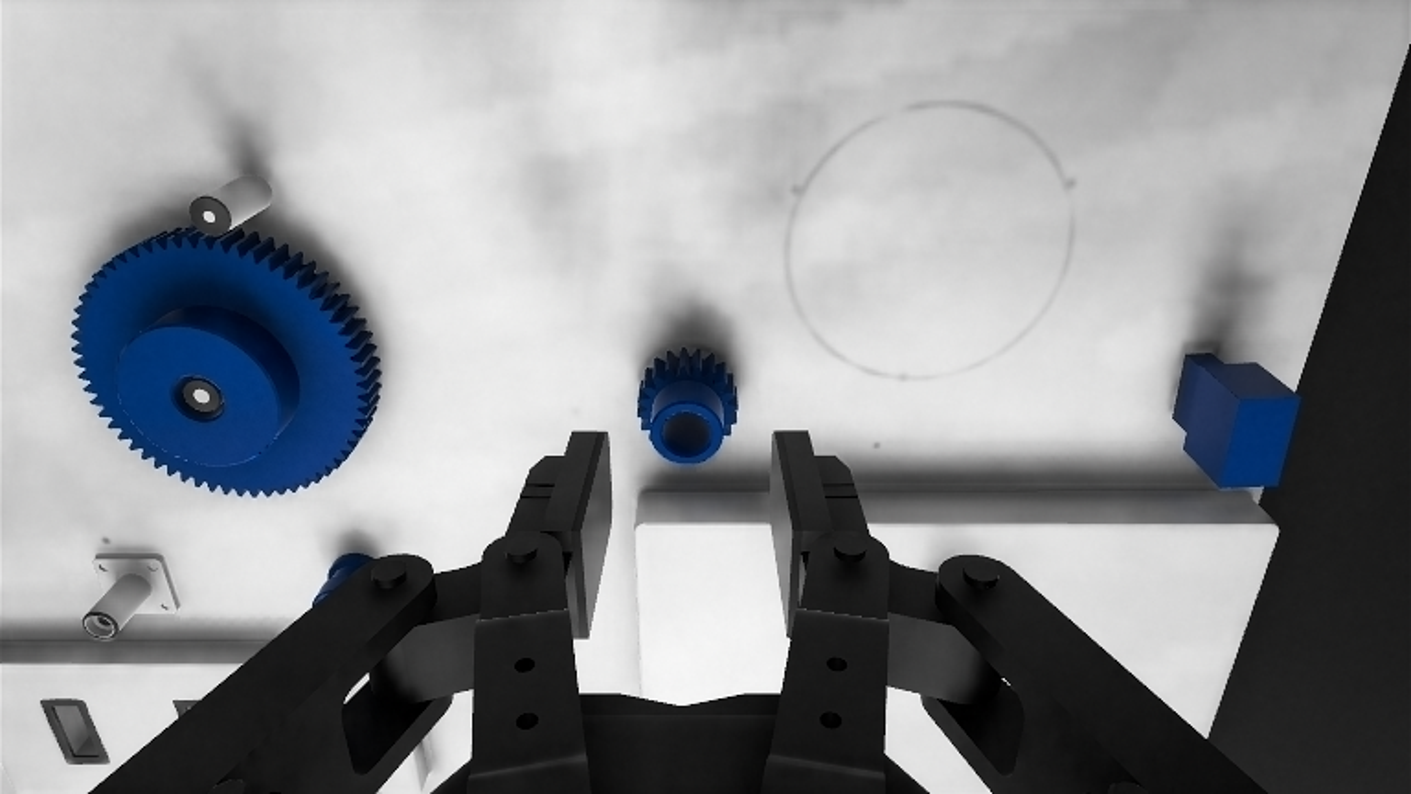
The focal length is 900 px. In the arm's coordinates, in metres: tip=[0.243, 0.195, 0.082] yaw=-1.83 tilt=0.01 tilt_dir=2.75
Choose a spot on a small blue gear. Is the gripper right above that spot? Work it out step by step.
Small blue gear: pixel (680, 386)
Spot straight below the gripper: (693, 401)
Gap right in the image ≈ -0.003 m
Gap up in the image ≈ 0.010 m
Image right, in the arm's axes = (cos(yaw), sin(yaw)) = (cos(-1.83), sin(-1.83)) = (-0.256, -0.967)
Image up, in the arm's axes = (-sin(yaw), cos(yaw)) = (0.967, -0.256)
Move = gap right · image right + gap up · image up = -0.003 · (-0.256, -0.967) + 0.010 · (0.967, -0.256) = (0.010, 0.000) m
Target = tip + move = (0.243, 0.195) + (0.010, 0.000) = (0.253, 0.195) m
Length of the move = √(0.010² + 0.000²) = 0.010 m
Lined up (within 0.02 m)? 0.010 < 0.02, so yes
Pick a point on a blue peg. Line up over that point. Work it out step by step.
Blue peg: pixel (1252, 431)
Spot straight below the gripper: (693, 401)
Gap right in the image ≈ 0.113 m
Gap up in the image ≈ 0.007 m (measured in the arm's xy plane; from this camera angle, the point appears below the landing spot)
Image right, in the arm's axes = (cos(yaw), sin(yaw)) = (cos(-1.83), sin(-1.83)) = (-0.256, -0.967)
Image up, in the arm's axes = (-sin(yaw), cos(yaw)) = (0.967, -0.256)
Move = gap right · image right + gap up · image up = 0.113 · (-0.256, -0.967) + 0.007 · (0.967, -0.256) = (-0.022, -0.111) m
Target = tip + move = (0.243, 0.195) + (-0.022, -0.111) = (0.221, 0.084) m
Length of the move = √((-0.022)² + (-0.111)²) = 0.113 m
Lined up before moving (within 0.02 m)? 0.113 ≥ 0.02, so no
